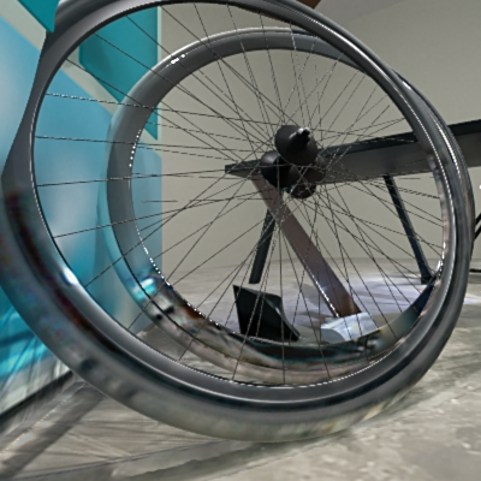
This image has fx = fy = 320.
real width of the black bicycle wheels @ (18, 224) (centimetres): 59
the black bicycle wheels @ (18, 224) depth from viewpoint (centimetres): 29
